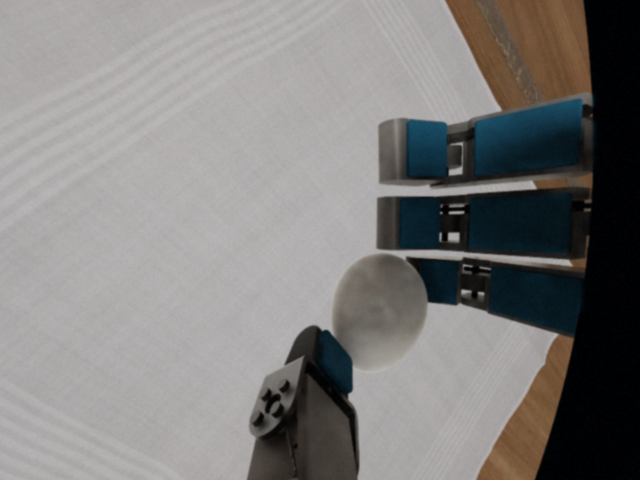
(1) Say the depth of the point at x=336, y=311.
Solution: 11.8 cm.
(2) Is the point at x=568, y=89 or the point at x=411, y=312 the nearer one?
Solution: The point at x=411, y=312.
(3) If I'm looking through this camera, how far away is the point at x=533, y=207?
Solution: 9.3 cm.
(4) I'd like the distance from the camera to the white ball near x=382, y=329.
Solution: 10.4 cm.
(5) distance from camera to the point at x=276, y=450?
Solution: 6.7 cm.
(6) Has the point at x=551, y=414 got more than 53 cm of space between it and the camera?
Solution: No.
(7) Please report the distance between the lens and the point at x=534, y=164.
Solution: 9.0 cm.
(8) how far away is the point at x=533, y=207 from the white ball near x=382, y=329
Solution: 7.5 cm.
